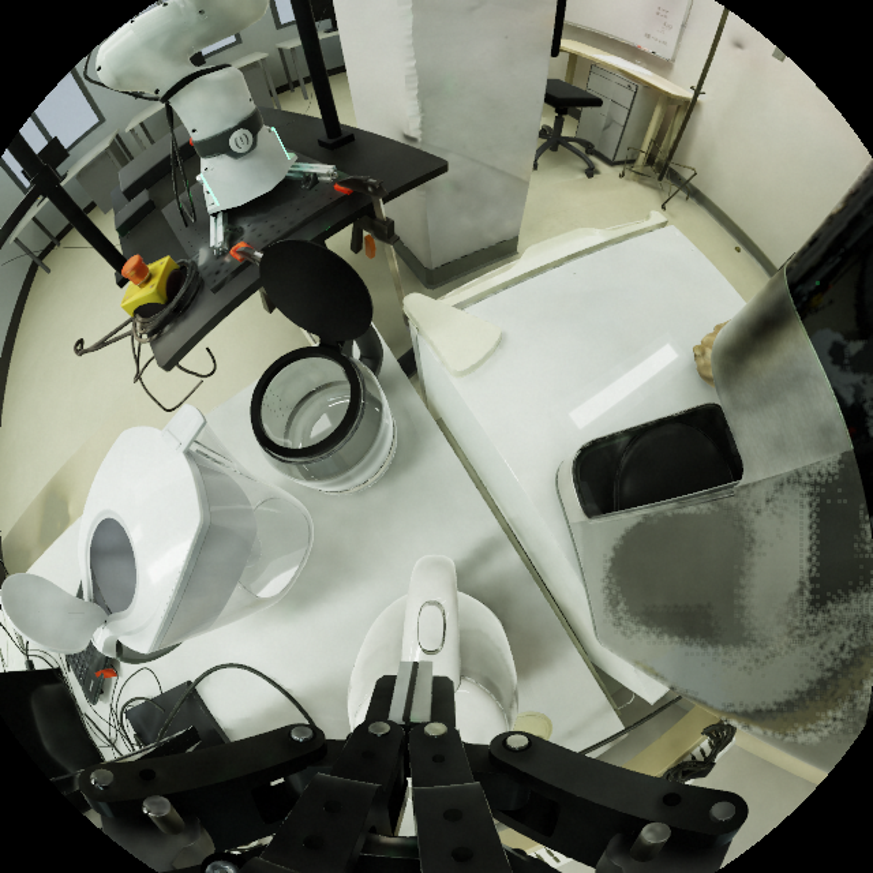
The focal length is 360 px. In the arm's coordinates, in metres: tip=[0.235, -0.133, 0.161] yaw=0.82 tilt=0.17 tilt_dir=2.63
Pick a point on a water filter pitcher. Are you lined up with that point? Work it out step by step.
Water filter pitcher: at (259, 542)
Going straight down, the gripper lands at: (431, 628)
Offset right in the image ≈ -0.155 m
Offset up in the image ≈ 0.046 m
Image right, in the arm's axes = (cos(yaw), sin(yaw)) = (cos(0.82), sin(0.82)) = (0.682, 0.731)
Image up, in the arm's axes = (-sin(yaw), cos(yaw)) = (-0.731, 0.682)
Move = offset right × image right + offset up × image up = -0.155 × (0.682, 0.731) + 0.046 × (-0.731, 0.682) = (-0.139, -0.082) m
Target = tip + move = (0.235, -0.133) + (-0.139, -0.082) = (0.096, -0.215) m
Length of the move = √((-0.139)² + (-0.082)²) = 0.161 m
Lined up (within 0.02 m)? 0.161 ≥ 0.02, so no
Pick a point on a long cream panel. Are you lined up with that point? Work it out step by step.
Long cream panel: at (523, 269)
Going straight down, the gripper lands at: (431, 628)
Offset right in the image ≈ 0.105 m
Offset up in the image ≈ 0.364 m
Image right, in the arm's axes = (cos(yaw), sin(yaw)) = (cos(0.82), sin(0.82)) = (0.682, 0.731)
Image up, in the arm's axes = (-sin(yaw), cos(yaw)) = (-0.731, 0.682)
Move = offset right × image right + offset up × image up = 0.105 × (0.682, 0.731) + 0.364 × (-0.731, 0.682) = (-0.194, 0.325) m
Target = tip + move = (0.235, -0.133) + (-0.194, 0.325) = (0.041, 0.192) m
Length of the move = √((-0.194)² + 0.325²) = 0.378 m
Lined up (within 0.02 m)? 0.378 ≥ 0.02, so no
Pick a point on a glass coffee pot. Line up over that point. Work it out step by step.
Glass coffee pot: at (319, 444)
Going straight down, the gripper lands at: (431, 628)
Offset right in the image ≈ -0.106 m
Offset up in the image ≈ 0.139 m
Image right, in the arm's axes = (cos(yaw), sin(yaw)) = (cos(0.82), sin(0.82)) = (0.682, 0.731)
Image up, in the arm's axes = (-sin(yaw), cos(yaw)) = (-0.731, 0.682)
Move = offset right × image right + offset up × image up = -0.106 × (0.682, 0.731) + 0.139 × (-0.731, 0.682) = (-0.174, 0.017) m
Target = tip + move = (0.235, -0.133) + (-0.174, 0.017) = (0.061, -0.116) m
Length of the move = √((-0.174)² + 0.017²) = 0.175 m
Lined up before the move (within 0.02 m)? 0.175 ≥ 0.02, so no
